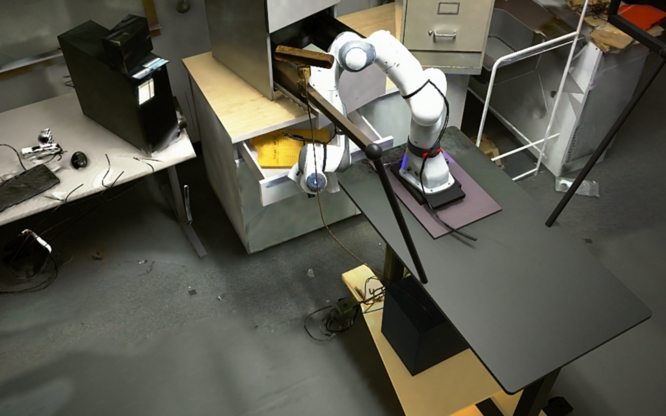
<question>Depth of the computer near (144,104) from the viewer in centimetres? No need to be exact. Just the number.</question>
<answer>273</answer>
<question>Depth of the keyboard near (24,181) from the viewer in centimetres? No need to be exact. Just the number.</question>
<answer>280</answer>
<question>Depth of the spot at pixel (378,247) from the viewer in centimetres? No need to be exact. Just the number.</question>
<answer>349</answer>
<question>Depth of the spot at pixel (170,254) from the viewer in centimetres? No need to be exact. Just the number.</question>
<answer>345</answer>
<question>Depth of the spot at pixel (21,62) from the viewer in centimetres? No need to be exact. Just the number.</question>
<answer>305</answer>
